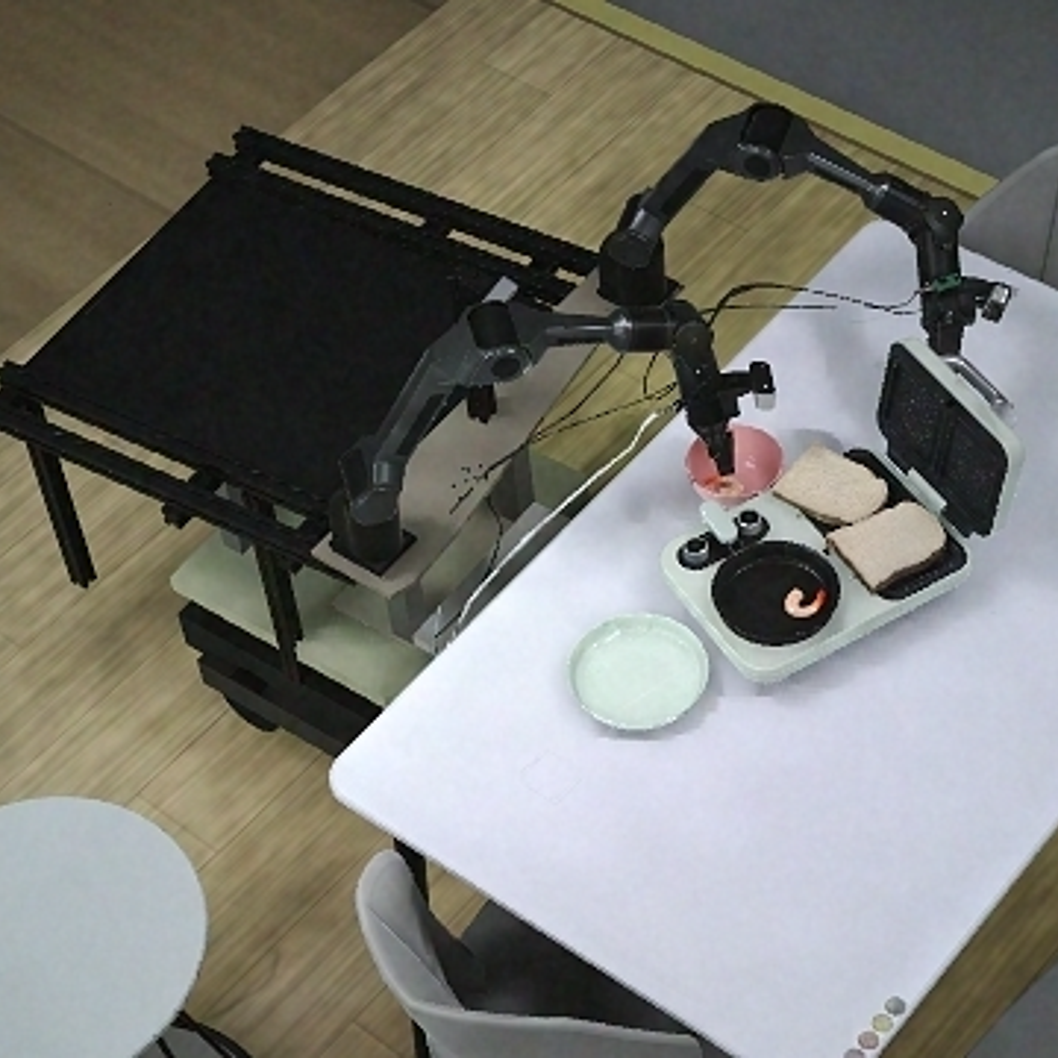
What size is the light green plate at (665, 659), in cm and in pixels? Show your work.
Real span: about 18.0 cm
Edges: (567, 671), (707, 671)
Span in pixels = 707 - 567 = 140 px
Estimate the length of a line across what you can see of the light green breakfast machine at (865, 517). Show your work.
Real span: about 47.9 cm
Edges: (720, 647), (1002, 396)
Span in pixels = sqrt((1002 - 720)^2 + (647 - 396)^2) = 378 px
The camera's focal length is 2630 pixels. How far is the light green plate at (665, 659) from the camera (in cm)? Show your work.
Depth = focal length * real span / span in pixels = 2630 * 18.0 / 140 = 338.1 cm
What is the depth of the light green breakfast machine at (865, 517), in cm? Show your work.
Depth = focal length * real span / span in pixels = 2630 * 47.9 / 378 = 333.3 cm
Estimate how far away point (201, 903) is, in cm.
343.3
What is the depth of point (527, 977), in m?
3.425
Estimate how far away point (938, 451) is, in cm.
340.0
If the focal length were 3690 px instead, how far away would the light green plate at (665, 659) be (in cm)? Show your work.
Depth = focal length * real span / span in pixels = 3690 * 18.0 / 140 = 474.4 cm
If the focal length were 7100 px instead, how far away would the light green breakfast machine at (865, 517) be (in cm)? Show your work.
Depth = focal length * real span / span in pixels = 7100 * 47.9 / 378 = 899.7 cm
